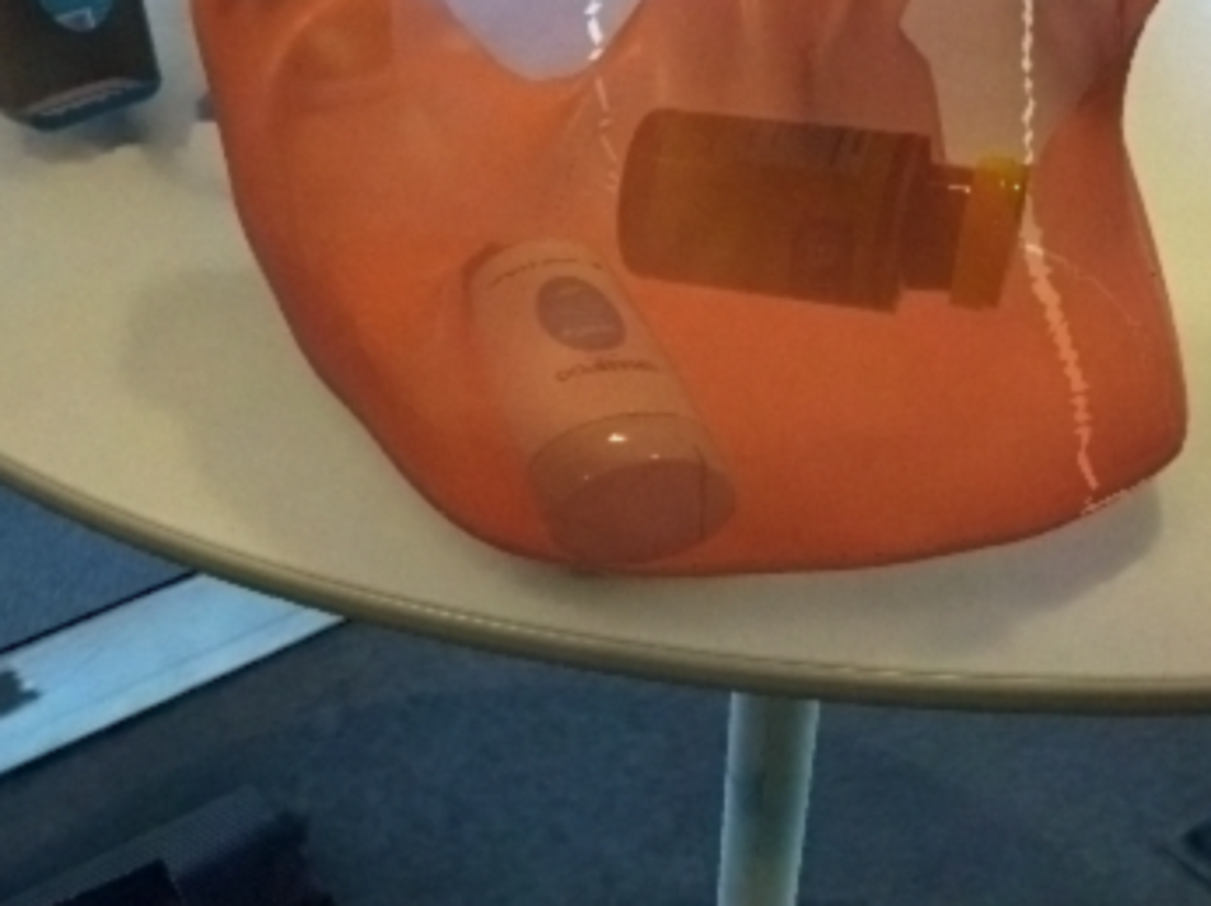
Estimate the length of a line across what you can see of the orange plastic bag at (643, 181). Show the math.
Physical size ≈ 20.4 cm
Edges: (231, 181), (1136, 181)
Apparent size = 1136 − 231 = 905 px
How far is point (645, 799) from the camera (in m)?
1.696
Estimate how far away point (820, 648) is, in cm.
30.5
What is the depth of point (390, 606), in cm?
32.4
